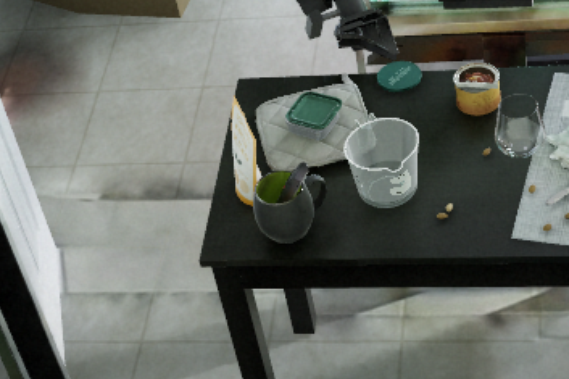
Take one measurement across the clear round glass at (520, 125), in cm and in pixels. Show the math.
True span ≈ 11.6 cm
Edges: (520, 93), (520, 158)
Apparent span = 158 - 93 = 65 px
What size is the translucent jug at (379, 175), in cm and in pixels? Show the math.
True span ≈ 16.3 cm
Edges: (378, 207), (382, 117)
Apparent span = √((382 - 378)² + (207 - 117)²) = 90 px
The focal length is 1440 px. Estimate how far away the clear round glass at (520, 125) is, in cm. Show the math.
Depth = focal length · true span / apparent span = 1440 · 11.6 / 65 = 257.0 cm
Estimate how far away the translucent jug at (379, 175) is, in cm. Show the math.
Depth = focal length · true span / apparent span = 1440 · 16.3 / 90 = 260.8 cm
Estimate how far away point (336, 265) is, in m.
2.550
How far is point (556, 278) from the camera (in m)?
2.514
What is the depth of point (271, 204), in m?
2.510
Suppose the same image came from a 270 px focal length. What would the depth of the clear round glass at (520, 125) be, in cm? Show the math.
Depth = focal length · true span / apparent span = 270 · 11.6 / 65 = 48.2 cm
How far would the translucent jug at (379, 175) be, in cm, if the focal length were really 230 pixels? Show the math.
Depth = focal length · true span / apparent span = 230 · 16.3 / 90 = 41.7 cm
